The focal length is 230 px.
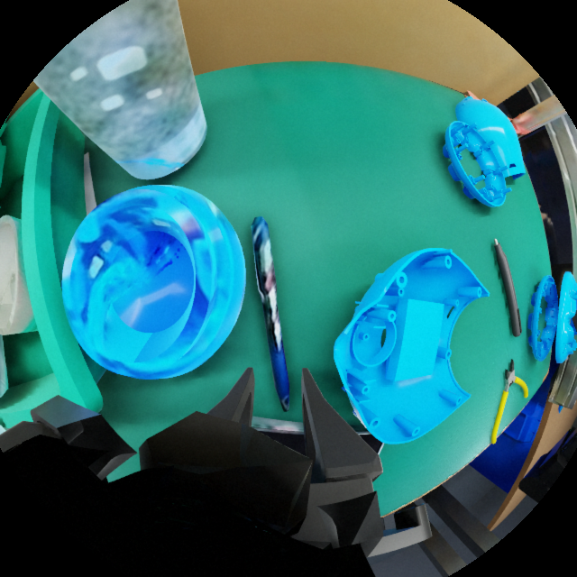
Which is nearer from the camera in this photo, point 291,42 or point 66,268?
point 66,268

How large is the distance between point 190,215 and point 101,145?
0.09 metres

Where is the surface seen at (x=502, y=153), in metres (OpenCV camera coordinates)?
(0.285, -0.179, 0.165)

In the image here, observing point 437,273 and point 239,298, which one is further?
point 437,273

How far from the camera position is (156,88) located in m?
0.06

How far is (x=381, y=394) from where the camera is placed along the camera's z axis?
0.513 ft

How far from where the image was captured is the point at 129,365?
0.08 meters

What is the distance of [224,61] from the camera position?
143 millimetres

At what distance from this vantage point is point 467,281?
5.61 inches

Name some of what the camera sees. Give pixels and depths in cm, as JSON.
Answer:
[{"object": "large blue plastic housing", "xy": [406, 400], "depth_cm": 15.5}, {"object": "blue plastic ring", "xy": [544, 290], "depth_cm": 18.9}, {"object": "blue patterned pen", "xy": [273, 322], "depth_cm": 15.0}]

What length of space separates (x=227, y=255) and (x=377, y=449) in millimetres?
209

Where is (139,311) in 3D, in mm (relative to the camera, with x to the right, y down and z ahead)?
(-85, 13, 110)

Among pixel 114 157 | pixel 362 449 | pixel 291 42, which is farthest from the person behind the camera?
pixel 291 42

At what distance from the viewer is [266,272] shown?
14.8cm

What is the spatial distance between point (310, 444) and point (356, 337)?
0.260 ft

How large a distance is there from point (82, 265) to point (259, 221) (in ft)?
0.37

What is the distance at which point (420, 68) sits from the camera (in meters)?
0.17

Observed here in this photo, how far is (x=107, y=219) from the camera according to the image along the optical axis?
8.2cm
